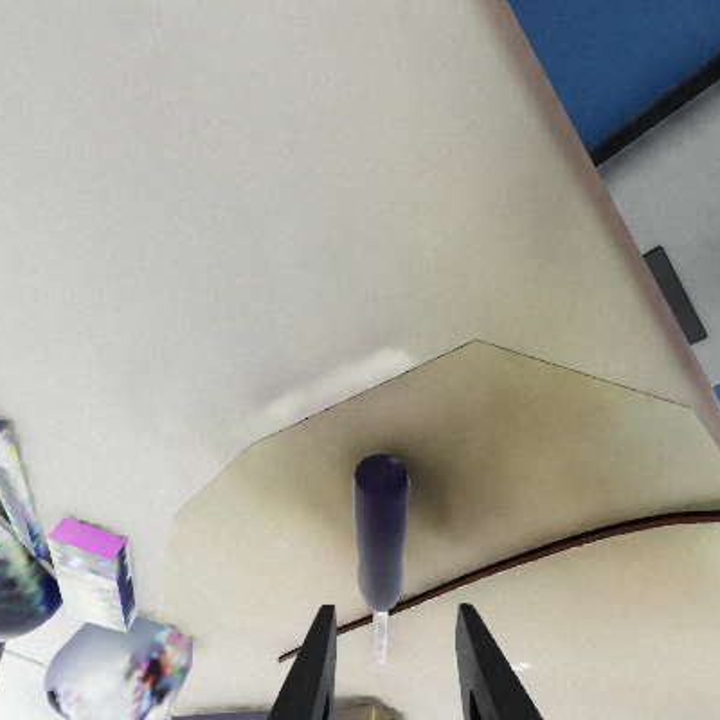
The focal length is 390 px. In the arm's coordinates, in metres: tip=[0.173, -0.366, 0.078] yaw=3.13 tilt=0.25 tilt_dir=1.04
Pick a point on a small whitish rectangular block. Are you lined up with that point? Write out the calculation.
Small whitish rectangular block: at (108, 580)
Where the gripper would land: (400, 570)
Gap right in the image ≈ -0.102 m
Gap up in the image ≈ -0.036 m
Image right, in the arm's axes = (cos(yaw), sin(yaw)) = (cos(3.13), sin(3.13)) = (-1.000, 0.012)
Image up, in the arm's axes = (-sin(yaw), cos(yaw)) = (-0.012, -1.000)
Move = gap right · image right + gap up · image up = -0.102 · (-1.000, 0.012) + (-0.036) · (-0.012, -1.000) = (0.102, 0.035) m
New position = tip + move = (0.173, -0.366) + (0.102, 0.035) = (0.275, -0.331) m
Length of the move = √(0.102² + 0.035²) = 0.108 m
Lined up (within 0.02 m)? 0.108 ≥ 0.02, so no
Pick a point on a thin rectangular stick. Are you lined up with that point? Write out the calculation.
Thin rectangular stick: at (17, 497)
Where the gripper would land: (400, 570)
Gap right in the image ≈ -0.118 m
Gap up in the image ≈ 0.003 m
Image right, in the arm's axes = (cos(yaw), sin(yaw)) = (cos(3.13), sin(3.13)) = (-1.000, 0.012)
Image up, in the arm's axes = (-sin(yaw), cos(yaw)) = (-0.012, -1.000)
Move = gap right · image right + gap up · image up = -0.118 · (-1.000, 0.012) + 0.003 · (-0.012, -1.000) = (0.118, -0.004) m
New position = tip + move = (0.173, -0.366) + (0.118, -0.004) = (0.291, -0.370) m
Length of the move = √(0.118² + (-0.004)²) = 0.118 m
Lined up (within 0.02 m)? 0.118 ≥ 0.02, so no
